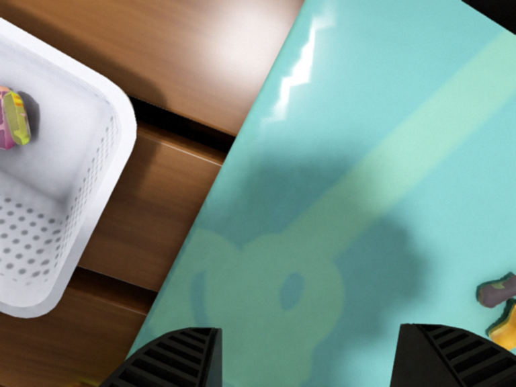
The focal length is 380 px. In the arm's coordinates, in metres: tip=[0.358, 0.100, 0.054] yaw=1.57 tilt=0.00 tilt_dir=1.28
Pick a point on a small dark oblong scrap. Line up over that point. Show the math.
Small dark oblong scrap: pixel (489, 293)
Going straight down, the gripper lands at: (286, 237)
Offset right in the image ≈ 0.081 m
Offset up in the image ≈ -0.023 m
Image right, in the arm's axes = (cos(yaw), sin(yaw)) = (cos(1.57), sin(1.57)) = (0.001, 1.000)
Image up, in the arm's axes = (-sin(yaw), cos(yaw)) = (-1.000, 0.001)
Move = offset right × image right + offset up × image up = 0.081 × (0.001, 1.000) + (-0.023) × (-1.000, 0.001) = (0.023, 0.081) m
Target = tip + move = (0.358, 0.100) + (0.023, 0.081) = (0.381, 0.181) m
Length of the move = √(0.023² + 0.081²) = 0.084 m
Lined up to begin with (within 0.02 m)? 0.084 ≥ 0.02, so no
